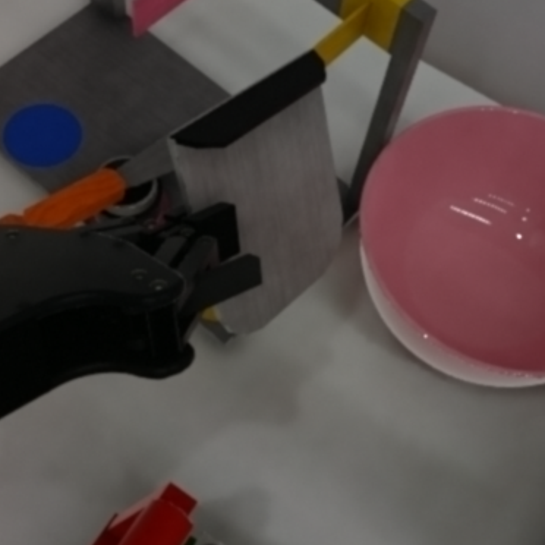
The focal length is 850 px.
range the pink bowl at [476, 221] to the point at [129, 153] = 20.1 centimeters
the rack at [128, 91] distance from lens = 50.8 centimeters
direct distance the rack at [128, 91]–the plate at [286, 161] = 21.9 centimeters
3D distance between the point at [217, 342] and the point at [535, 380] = 16.0 centimeters
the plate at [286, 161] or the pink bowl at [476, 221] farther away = the pink bowl
